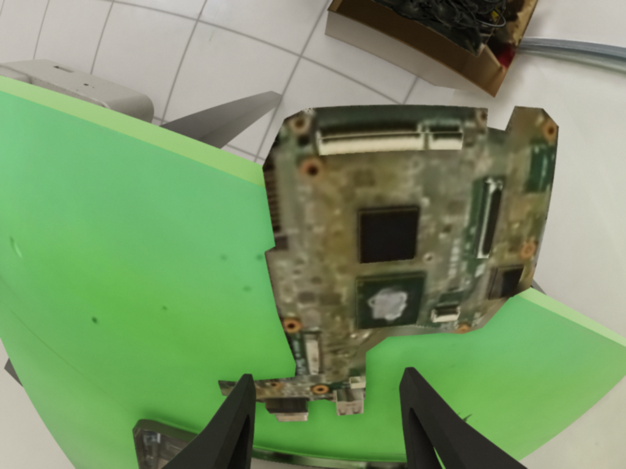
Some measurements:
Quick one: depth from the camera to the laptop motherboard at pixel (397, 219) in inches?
3.4
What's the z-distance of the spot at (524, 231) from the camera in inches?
3.5
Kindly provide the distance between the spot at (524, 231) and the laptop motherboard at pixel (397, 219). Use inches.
1.9
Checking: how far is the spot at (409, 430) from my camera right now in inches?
3.6
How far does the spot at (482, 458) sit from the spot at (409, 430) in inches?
1.6
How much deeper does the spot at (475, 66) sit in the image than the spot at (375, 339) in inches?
16.7
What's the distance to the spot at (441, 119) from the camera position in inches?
2.9
